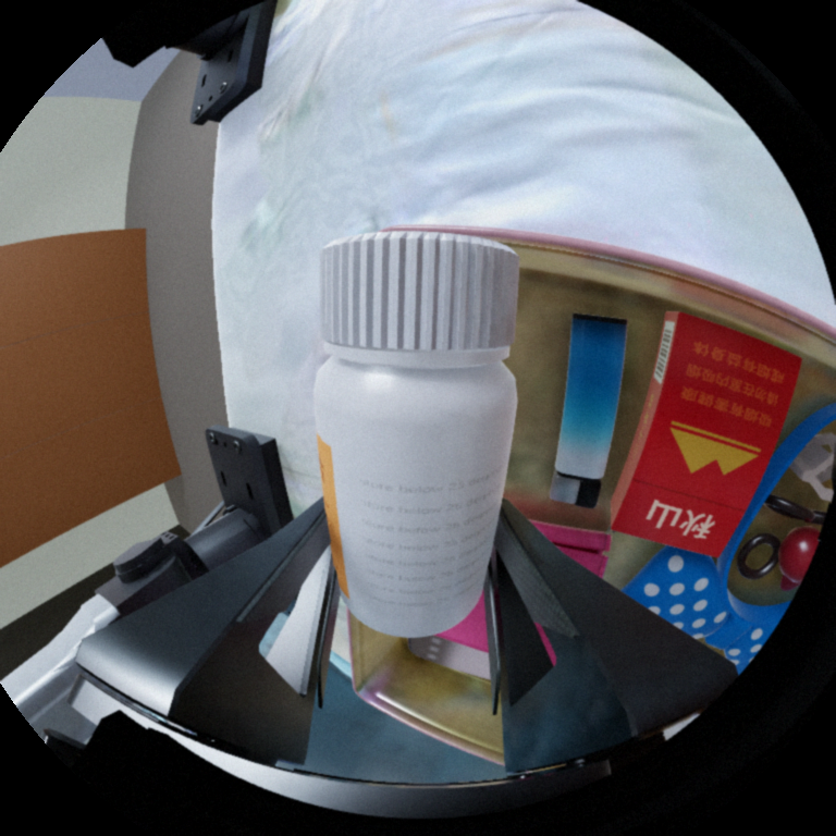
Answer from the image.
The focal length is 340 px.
> How far must I translate sideways so my jaws align with the blue gradient stick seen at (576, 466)?
Right by 6.5 cm
> I'd like the distance from the camera to the blue gradient stick.
About 12.7 cm
